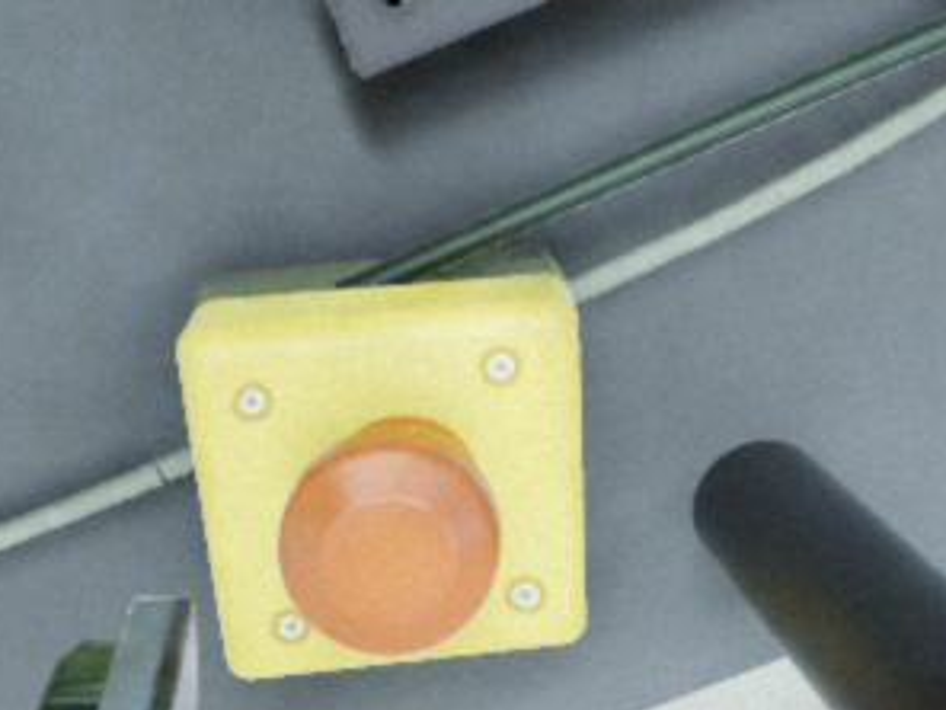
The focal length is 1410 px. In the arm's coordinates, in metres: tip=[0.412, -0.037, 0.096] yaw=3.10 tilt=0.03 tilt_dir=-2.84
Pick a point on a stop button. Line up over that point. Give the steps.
Stop button: pixel (356, 526)
Spot straight below the gripper: (464, 408)
Gap right in the image ≈ -0.022 m
Gap up in the image ≈ -0.009 m
Image right, in the arm's axes = (cos(yaw), sin(yaw)) = (cos(3.10), sin(3.10)) = (-0.999, 0.042)
Image up, in the arm's axes = (-sin(yaw), cos(yaw)) = (-0.042, -0.999)
Move = gap right × image right + gap up × image up = -0.022 × (-0.999, 0.042) + (-0.009) × (-0.042, -0.999) = (0.022, 0.008) m
New position = tip + move = (0.412, -0.037) + (0.022, 0.008) = (0.434, -0.029) m
Length of the move = √(0.022² + 0.008²) = 0.023 m
Lined up before moving (within 0.02 m)? 0.023 ≥ 0.02, so no
